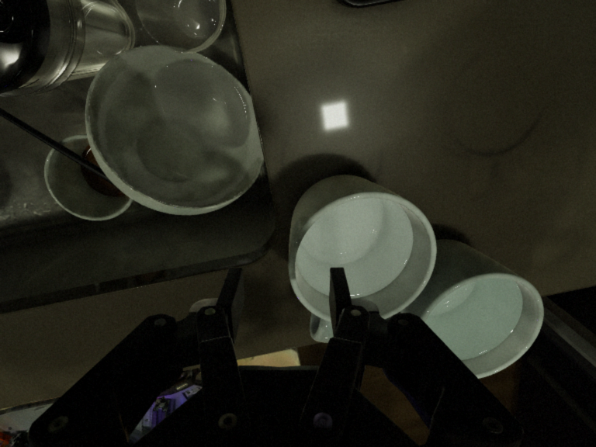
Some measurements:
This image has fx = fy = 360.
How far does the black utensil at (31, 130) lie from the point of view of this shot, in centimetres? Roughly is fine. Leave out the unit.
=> 34
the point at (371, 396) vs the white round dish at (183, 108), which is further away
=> point at (371, 396)
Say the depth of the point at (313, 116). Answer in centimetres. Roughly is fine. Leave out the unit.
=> 25
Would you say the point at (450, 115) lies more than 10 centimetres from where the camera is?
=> Yes
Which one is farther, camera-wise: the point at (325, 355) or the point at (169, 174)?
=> point at (169, 174)
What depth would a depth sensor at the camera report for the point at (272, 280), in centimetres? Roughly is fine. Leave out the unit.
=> 30
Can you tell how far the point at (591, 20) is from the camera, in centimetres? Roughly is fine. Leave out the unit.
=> 24
